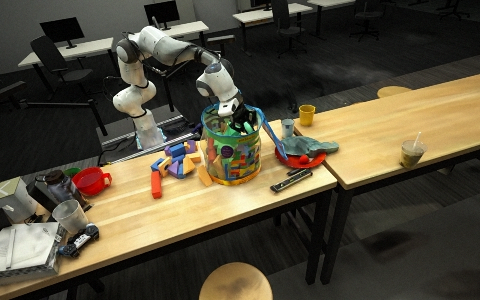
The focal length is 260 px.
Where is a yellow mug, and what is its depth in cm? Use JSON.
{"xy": [305, 110], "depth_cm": 159.9}
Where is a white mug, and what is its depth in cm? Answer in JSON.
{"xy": [288, 129], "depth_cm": 145.2}
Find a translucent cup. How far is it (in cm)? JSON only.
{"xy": [69, 216], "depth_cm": 103.0}
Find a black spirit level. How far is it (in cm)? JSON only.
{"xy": [277, 188], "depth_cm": 118.6}
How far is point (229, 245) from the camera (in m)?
2.15
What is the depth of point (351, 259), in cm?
195.3
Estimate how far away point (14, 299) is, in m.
0.97
